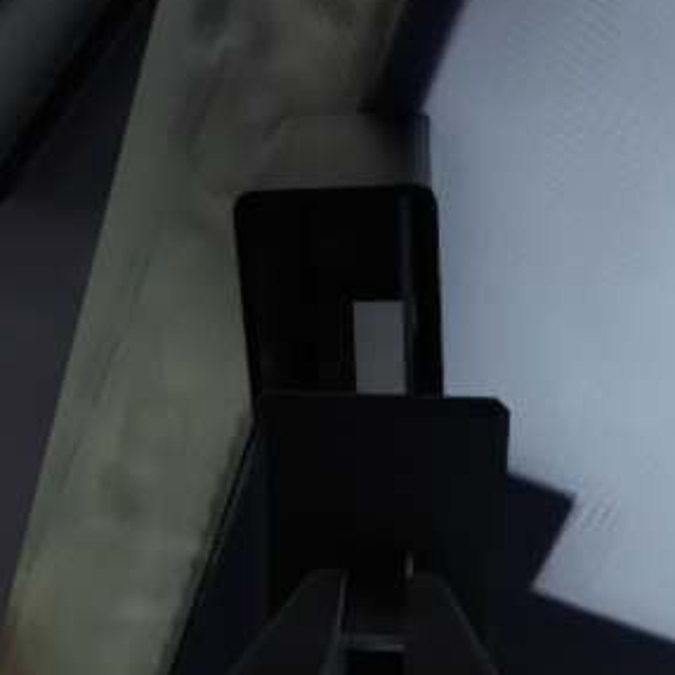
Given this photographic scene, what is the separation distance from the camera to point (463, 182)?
0.634 ft

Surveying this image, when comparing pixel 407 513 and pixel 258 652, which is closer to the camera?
pixel 258 652

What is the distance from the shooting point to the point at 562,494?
0.209 metres

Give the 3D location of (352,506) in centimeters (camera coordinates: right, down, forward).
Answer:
(0.1, 1.5, 11.5)

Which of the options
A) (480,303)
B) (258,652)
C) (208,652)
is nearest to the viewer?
(258,652)

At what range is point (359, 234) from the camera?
162 mm

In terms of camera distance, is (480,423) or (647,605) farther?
(647,605)

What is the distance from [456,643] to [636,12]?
0.118 metres

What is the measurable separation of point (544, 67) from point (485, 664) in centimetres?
11.7

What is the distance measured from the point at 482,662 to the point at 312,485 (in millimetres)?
29

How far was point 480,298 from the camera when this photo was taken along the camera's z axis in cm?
19.9

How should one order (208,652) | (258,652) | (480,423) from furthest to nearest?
(208,652) → (480,423) → (258,652)

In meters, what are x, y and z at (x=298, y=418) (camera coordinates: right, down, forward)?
(-0.003, 0.007, 0.113)

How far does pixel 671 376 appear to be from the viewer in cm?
20.1

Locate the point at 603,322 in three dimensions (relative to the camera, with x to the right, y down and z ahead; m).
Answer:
(0.042, -0.002, 0.199)

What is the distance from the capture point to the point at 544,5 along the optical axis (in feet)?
0.605

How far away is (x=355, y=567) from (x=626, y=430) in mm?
103

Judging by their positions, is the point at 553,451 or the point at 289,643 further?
the point at 553,451

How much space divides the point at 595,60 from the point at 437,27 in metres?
0.023

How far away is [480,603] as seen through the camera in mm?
118

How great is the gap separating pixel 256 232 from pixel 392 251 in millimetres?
20

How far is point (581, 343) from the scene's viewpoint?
20.0 centimetres

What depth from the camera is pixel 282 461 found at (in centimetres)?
11.4
